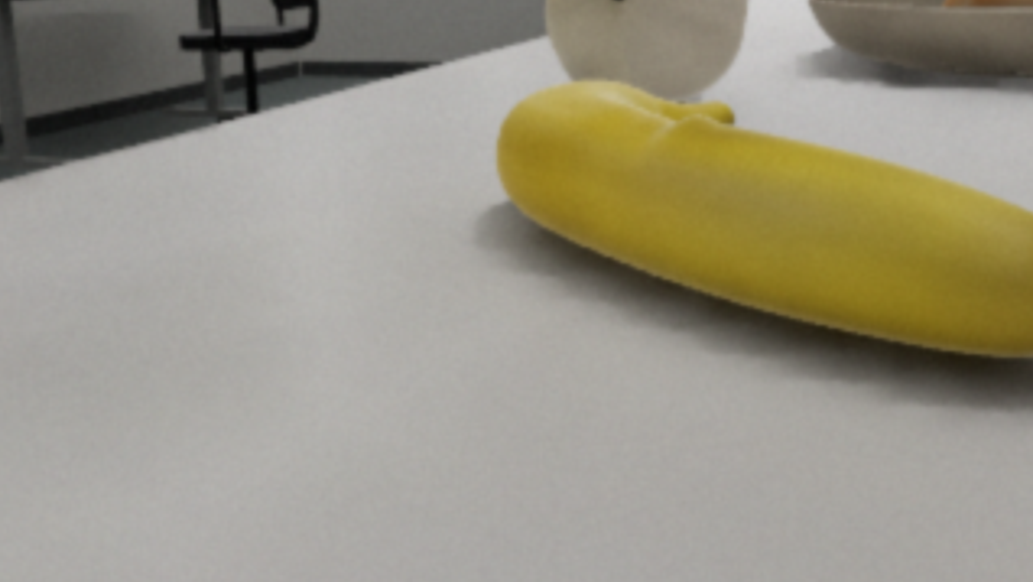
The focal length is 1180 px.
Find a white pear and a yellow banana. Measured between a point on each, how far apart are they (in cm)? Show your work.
White pear: at (664, 37), depth ≈ 40.5 cm
Yellow banana: at (631, 154), depth ≈ 22.4 cm
Gap across the image ≈ 6.5 cm
Depth gap = 40.5 − 22.4 = 18.1 cm
Total distance = √(gap across the image² + depth gap²) = √(6.5² + 18.1²) = 19.2 cm
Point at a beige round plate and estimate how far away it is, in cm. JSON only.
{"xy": [930, 30], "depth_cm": 48.1}
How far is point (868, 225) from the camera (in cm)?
18.1
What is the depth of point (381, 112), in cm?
47.9
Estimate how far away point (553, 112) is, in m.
0.258
